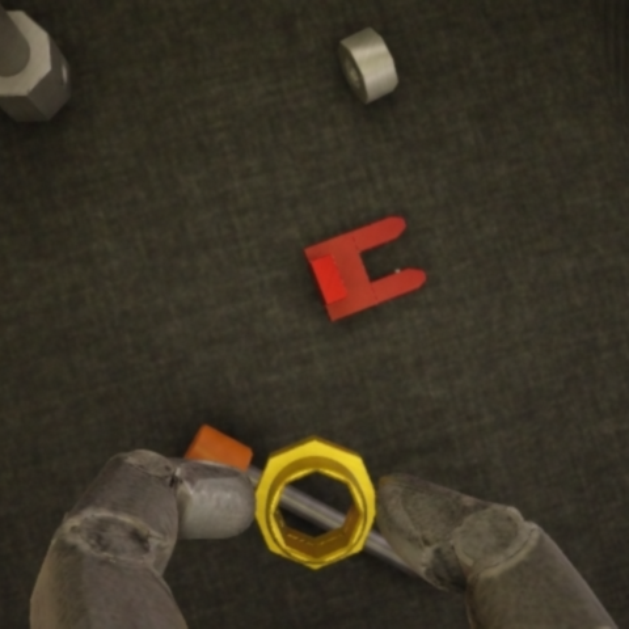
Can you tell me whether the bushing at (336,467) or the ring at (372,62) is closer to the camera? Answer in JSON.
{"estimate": "bushing"}
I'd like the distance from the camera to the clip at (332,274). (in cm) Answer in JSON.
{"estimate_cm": 28.2}
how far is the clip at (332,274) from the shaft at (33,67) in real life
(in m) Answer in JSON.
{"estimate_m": 0.119}
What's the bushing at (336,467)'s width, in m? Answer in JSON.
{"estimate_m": 0.026}
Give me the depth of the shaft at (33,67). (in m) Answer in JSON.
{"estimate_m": 0.267}
